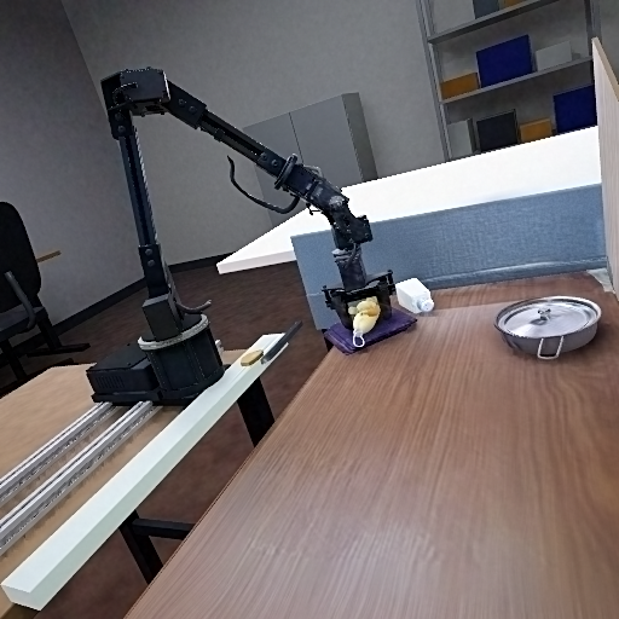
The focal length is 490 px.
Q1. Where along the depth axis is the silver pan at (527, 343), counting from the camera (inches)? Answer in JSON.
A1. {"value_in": 20.1}

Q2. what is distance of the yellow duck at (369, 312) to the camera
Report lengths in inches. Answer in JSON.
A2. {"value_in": 25.8}

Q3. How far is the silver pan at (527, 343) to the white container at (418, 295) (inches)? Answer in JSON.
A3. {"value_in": 8.2}

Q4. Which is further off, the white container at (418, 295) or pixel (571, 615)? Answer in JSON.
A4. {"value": "white container at (418, 295)"}

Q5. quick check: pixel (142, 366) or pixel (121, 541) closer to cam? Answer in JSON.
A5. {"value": "pixel (142, 366)"}

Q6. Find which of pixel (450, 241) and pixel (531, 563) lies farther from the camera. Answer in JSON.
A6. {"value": "pixel (450, 241)"}

